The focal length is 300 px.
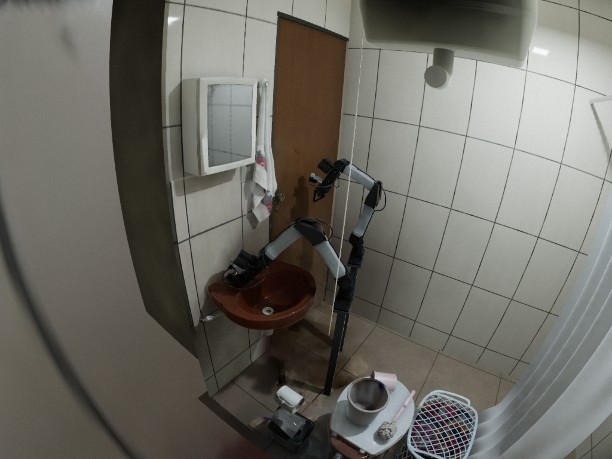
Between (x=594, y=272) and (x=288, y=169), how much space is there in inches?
61.49

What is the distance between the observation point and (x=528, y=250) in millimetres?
1496

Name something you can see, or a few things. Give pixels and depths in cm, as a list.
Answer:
- small bucket (363,403): 124.7 cm
- terracotta toilet (338,447): 107.0 cm
- white wall cabinet (190,144): 101.2 cm
- mirrored cabinet door (216,147): 104.8 cm
- white flowered towel (263,190): 142.2 cm
- black waste bin (282,438): 128.3 cm

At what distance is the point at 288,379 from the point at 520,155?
1.990m

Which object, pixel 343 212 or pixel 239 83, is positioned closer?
pixel 239 83

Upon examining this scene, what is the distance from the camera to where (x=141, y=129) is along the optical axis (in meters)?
1.355

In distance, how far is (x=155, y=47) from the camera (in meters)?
1.092

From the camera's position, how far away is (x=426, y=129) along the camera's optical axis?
166.2 centimetres

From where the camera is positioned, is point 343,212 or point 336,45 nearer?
point 336,45

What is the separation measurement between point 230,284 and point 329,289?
1.275 meters

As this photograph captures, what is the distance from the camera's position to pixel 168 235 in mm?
1493

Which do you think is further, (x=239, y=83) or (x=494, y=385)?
(x=494, y=385)

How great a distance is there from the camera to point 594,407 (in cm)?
43.5

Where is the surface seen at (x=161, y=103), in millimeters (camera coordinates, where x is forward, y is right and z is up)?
(1180, -659, 575)

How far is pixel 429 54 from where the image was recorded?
58.16 inches

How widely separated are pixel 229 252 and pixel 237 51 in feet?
3.064

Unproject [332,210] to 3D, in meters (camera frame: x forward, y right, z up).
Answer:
(2.237, 0.198, 0.140)

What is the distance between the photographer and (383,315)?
2.302 meters
